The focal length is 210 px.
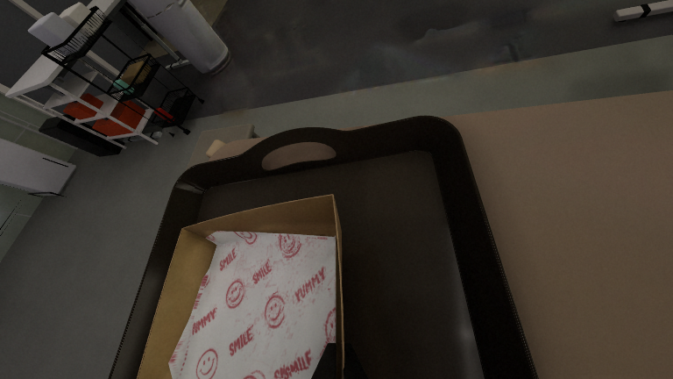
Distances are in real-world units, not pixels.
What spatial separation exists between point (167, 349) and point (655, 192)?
33.6 centimetres

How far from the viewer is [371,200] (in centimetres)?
18.5

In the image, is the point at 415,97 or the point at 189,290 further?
the point at 415,97

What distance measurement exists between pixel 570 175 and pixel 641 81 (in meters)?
1.560

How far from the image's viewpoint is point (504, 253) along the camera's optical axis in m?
0.144

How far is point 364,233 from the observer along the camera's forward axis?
6.90 inches

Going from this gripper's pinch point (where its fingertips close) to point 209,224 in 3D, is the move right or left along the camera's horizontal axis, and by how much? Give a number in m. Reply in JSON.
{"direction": "left", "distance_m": 0.098}

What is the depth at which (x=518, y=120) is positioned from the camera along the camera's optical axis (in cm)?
17.6

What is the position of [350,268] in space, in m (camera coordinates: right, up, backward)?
(0.011, -0.062, -0.168)

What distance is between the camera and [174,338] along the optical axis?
0.153 metres

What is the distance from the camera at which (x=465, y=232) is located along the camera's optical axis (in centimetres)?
14.4

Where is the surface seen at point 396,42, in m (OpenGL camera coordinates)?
(0.446, 1.091, -1.583)

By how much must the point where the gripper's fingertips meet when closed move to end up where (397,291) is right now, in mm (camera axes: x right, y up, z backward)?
(42, 2, -55)

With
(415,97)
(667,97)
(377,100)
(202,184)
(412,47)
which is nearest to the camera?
(667,97)

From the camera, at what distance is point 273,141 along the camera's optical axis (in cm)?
21.4

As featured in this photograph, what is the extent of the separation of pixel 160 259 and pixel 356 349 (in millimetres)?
200

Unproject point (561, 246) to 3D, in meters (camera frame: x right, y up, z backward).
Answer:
(0.144, -0.036, -0.136)

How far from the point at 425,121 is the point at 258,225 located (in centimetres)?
15.4

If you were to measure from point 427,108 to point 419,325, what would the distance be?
1.357 m

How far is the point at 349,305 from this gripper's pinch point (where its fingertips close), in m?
0.062

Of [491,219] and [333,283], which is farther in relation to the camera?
[491,219]

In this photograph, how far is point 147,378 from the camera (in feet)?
0.456

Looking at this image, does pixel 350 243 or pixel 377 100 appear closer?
pixel 350 243

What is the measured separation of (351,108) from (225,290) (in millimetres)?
1450

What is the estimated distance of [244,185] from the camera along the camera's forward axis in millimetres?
238

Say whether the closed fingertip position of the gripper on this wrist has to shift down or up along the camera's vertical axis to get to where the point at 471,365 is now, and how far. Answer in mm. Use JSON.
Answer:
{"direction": "down", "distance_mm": 29}

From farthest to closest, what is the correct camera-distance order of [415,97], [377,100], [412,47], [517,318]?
[412,47] → [377,100] → [415,97] → [517,318]
